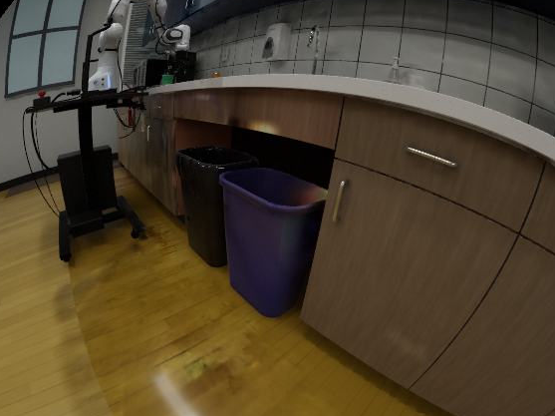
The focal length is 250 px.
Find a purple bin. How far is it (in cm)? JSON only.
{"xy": [262, 212], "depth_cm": 71.7}
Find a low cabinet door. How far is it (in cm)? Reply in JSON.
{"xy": [378, 247], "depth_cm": 55.7}
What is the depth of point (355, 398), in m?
0.650
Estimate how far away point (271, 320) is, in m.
0.923
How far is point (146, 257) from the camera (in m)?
1.127
